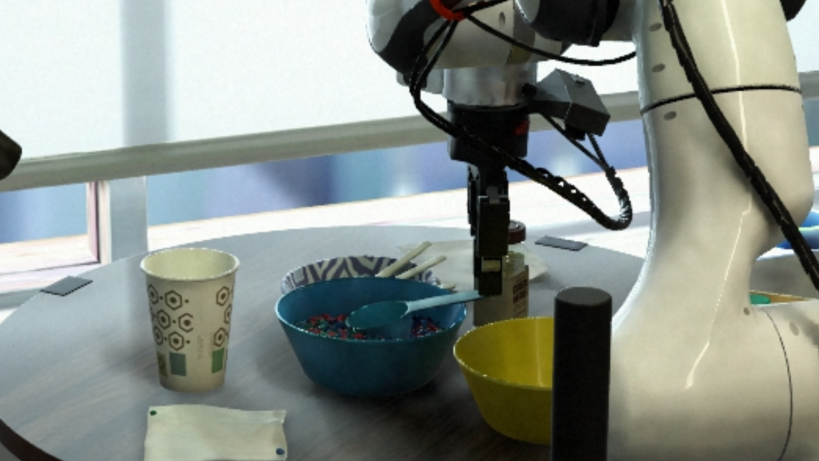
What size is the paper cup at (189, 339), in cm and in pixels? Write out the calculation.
Real size ~ 13.5 cm
Edges: (189, 248), (189, 393)
Size in the image = 393 - 248 = 145 px
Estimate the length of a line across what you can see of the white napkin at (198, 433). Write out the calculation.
Real size ~ 12.1 cm
Edges: (146, 435), (283, 431)
Size in the image = sqrt((283 - 146)**2 + (435 - 431)**2) = 137 px
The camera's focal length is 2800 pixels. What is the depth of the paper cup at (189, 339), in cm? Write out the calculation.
Distance = focal length * real size / size in the image = 2800 * 13.5 / 145 = 260.7 cm
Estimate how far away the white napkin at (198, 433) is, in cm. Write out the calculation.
Distance = focal length * real size / size in the image = 2800 * 12.1 / 137 = 247.3 cm
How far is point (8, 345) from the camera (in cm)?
265.2
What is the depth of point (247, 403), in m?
2.51
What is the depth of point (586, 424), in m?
1.46
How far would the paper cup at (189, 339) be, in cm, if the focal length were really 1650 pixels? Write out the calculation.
Distance = focal length * real size / size in the image = 1650 * 13.5 / 145 = 153.6 cm
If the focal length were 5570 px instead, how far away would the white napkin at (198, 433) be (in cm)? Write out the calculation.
Distance = focal length * real size / size in the image = 5570 * 12.1 / 137 = 491.9 cm
